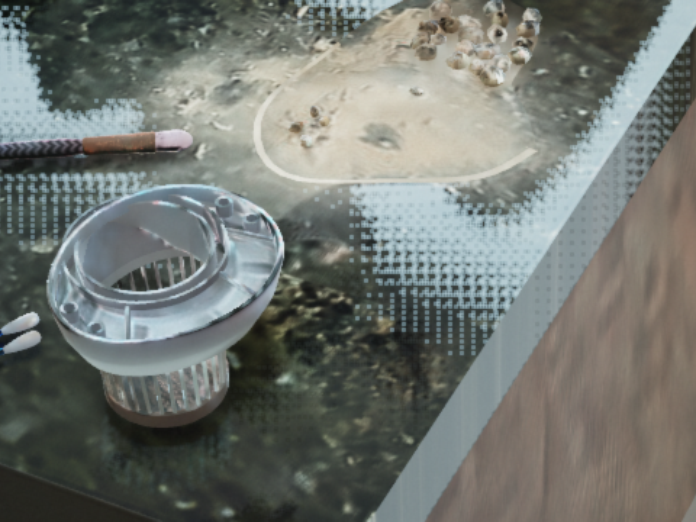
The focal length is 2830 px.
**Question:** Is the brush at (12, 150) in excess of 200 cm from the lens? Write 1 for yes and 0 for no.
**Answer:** 0

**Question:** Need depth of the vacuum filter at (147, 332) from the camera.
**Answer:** Approximately 102.9 cm

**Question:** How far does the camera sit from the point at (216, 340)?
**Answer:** Approximately 103.1 cm

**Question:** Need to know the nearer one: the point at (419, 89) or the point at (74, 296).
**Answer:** The point at (74, 296)

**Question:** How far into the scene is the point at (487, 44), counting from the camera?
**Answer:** Approximately 124.4 cm

